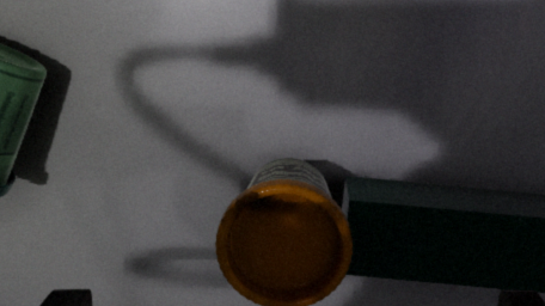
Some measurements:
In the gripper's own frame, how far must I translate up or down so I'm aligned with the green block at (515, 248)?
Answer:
Down: 0.04 metres
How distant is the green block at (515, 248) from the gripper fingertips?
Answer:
0.14 metres
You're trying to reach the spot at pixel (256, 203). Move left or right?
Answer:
Left
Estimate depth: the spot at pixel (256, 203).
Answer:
0.22 metres
